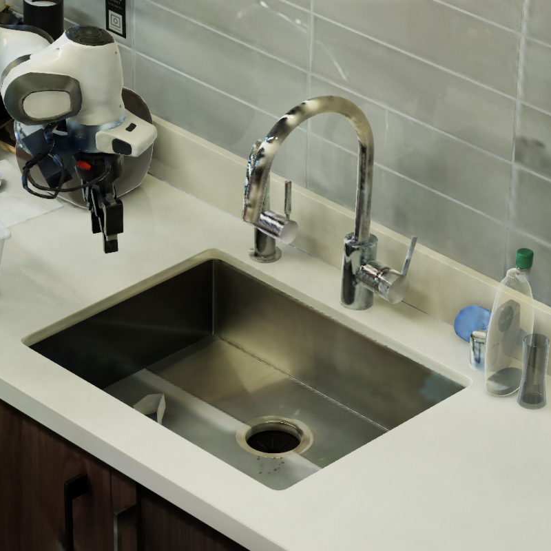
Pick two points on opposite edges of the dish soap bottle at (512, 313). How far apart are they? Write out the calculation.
Physical size: about 22.6 cm
Opposite edges: (494, 395), (528, 248)
Apparent size = sqrt((528 - 494)^2 + (395 - 248)^2) = 151 px
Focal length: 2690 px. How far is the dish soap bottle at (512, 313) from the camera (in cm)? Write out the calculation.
Distance = focal length * physical size / apparent size = 2690 * 22.6 / 151 = 402.6 cm
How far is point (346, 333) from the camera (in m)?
4.123
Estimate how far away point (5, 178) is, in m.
4.484
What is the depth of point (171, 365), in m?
4.290
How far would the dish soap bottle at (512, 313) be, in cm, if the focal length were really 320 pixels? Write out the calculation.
Distance = focal length * physical size / apparent size = 320 * 22.6 / 151 = 47.9 cm
